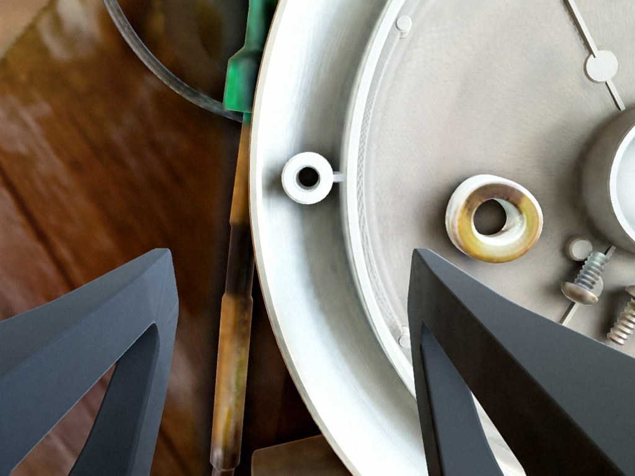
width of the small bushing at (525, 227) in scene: 2.2 cm.
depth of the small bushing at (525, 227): 14.4 cm.
